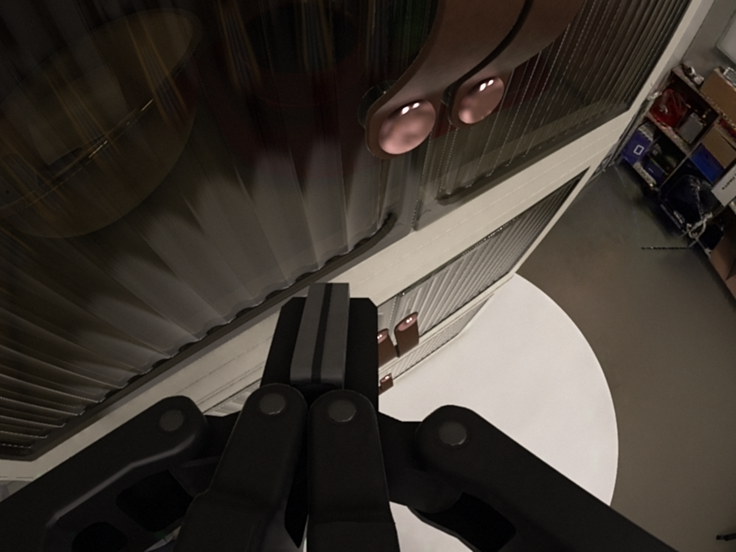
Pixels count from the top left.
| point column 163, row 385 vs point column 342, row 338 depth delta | 3.9 cm. |
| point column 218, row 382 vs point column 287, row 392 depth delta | 8.6 cm. |
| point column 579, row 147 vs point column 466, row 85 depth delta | 10.8 cm. |
